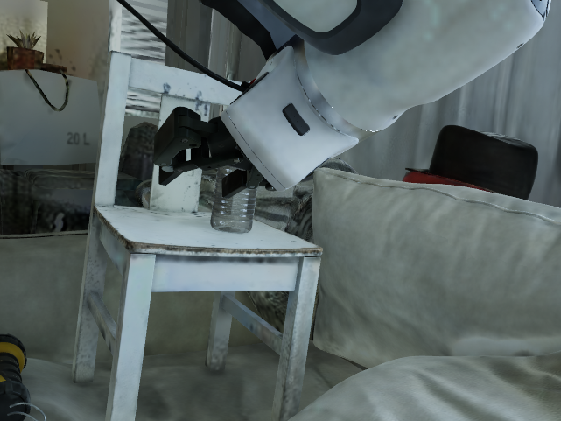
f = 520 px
Find the distance between the white chair seen at (171,231) and the camera.
Approx. 0.707 m
Which is nearest the camera out of point (164,186) and point (386,1)?
Point (386,1)
Along the viewing direction, how far away is point (201,81)?
Approx. 0.876 m
